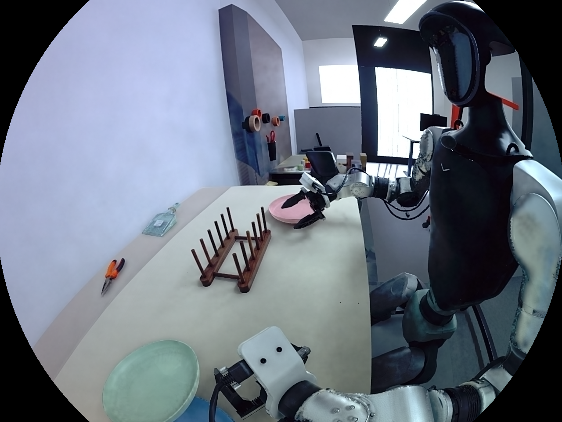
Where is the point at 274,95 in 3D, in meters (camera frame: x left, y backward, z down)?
(0.072, -1.820, -1.212)

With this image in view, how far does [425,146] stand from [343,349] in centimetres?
39.0

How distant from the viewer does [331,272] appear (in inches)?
15.96

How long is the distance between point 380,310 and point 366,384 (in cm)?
33.5

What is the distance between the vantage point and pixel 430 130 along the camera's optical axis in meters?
0.280

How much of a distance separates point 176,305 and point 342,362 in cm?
34.3

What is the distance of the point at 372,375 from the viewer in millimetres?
294

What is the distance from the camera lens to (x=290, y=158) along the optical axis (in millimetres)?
2311

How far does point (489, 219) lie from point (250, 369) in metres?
0.278

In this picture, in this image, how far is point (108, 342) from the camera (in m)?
0.231

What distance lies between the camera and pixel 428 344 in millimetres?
265

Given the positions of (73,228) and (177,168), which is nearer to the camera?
(73,228)

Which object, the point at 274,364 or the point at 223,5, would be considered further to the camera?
the point at 223,5

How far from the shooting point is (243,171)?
149.4 centimetres

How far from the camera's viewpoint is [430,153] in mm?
279

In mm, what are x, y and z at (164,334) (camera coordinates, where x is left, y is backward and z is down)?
(225, -279, 238)

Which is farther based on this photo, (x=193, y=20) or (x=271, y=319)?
(x=193, y=20)
